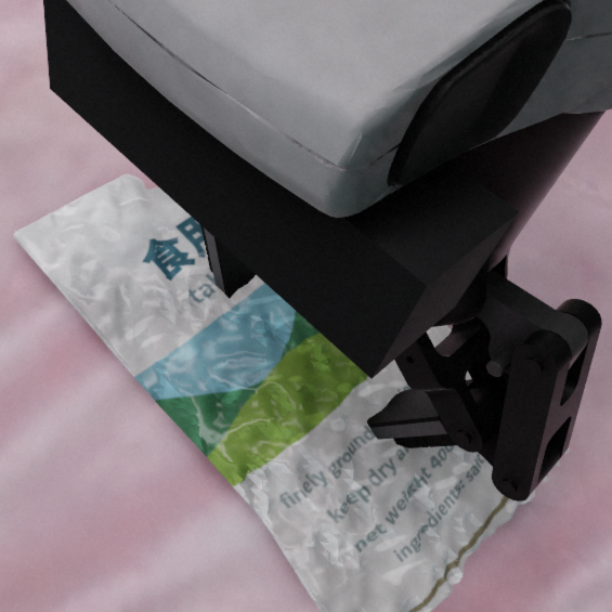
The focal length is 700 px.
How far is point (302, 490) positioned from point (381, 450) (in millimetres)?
32

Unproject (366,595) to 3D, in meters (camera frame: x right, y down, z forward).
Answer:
(0.020, 0.096, 0.226)

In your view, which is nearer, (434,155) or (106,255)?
(434,155)

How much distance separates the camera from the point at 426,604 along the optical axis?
23.2cm

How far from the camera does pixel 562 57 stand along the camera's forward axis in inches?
4.40

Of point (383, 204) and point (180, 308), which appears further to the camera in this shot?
point (180, 308)

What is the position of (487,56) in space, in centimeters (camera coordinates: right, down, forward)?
(2.3, -3.1, 9.3)

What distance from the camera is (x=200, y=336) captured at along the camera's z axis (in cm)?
25.8

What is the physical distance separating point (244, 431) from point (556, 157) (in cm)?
13.7

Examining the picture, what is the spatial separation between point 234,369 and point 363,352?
5.52 inches

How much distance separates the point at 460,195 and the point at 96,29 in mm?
62

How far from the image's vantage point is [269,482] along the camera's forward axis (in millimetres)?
238

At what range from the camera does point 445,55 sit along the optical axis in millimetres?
88

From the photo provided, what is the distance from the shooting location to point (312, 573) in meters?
0.225

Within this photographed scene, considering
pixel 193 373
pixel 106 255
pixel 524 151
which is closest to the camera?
pixel 524 151

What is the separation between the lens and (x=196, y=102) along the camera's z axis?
3.84 inches

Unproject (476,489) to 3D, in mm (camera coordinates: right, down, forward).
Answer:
(61, 67, 254)

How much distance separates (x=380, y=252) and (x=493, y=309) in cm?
9.7

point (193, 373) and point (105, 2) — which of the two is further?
point (193, 373)

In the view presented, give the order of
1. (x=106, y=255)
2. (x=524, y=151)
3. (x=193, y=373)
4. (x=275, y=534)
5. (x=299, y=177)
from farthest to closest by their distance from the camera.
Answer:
(x=106, y=255)
(x=193, y=373)
(x=275, y=534)
(x=524, y=151)
(x=299, y=177)

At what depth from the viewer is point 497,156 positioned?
0.146 m

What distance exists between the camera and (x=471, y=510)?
0.251 m
